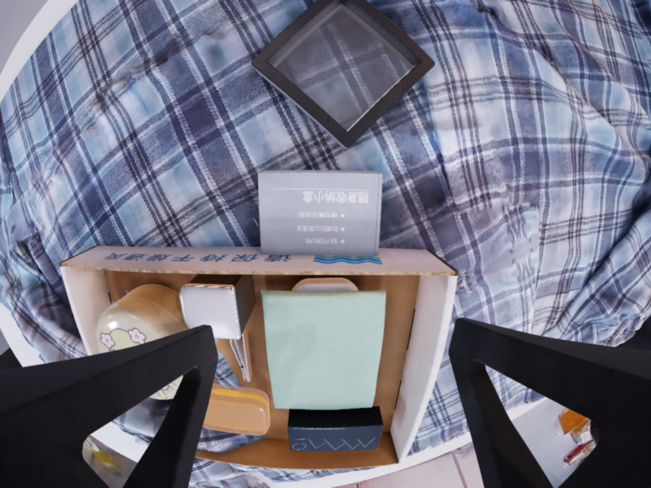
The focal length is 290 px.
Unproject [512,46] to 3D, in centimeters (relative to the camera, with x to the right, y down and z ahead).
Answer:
(12.1, -12.9, 13.2)

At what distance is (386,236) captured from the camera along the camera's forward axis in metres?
0.18

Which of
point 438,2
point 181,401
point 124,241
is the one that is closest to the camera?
point 181,401

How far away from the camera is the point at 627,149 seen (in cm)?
13.7

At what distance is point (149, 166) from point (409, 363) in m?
0.23

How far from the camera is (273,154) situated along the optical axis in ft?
0.53

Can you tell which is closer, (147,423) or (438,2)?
(438,2)

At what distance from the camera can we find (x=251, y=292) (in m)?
0.17

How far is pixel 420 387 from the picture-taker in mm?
173

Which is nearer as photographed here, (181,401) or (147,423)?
(181,401)

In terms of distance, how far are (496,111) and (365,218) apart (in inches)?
4.42

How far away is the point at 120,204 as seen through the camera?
0.549 ft

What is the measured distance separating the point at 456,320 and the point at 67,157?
26.2 cm

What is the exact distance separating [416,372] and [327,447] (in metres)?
0.09

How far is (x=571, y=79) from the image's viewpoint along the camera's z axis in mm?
141

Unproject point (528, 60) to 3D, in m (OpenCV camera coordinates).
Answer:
(0.135, -0.122, 0.134)

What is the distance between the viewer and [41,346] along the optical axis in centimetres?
15.6
